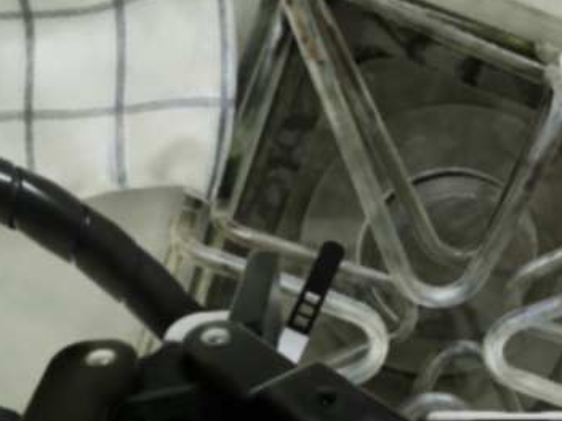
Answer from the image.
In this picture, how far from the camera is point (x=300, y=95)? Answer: 11.0 inches
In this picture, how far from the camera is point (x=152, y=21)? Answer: 8.7 inches
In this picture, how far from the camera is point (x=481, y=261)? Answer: 8.3 inches
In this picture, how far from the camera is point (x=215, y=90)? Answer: 8.7 inches
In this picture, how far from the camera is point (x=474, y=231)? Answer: 10.9 inches
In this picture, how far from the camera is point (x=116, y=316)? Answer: 11.9 inches
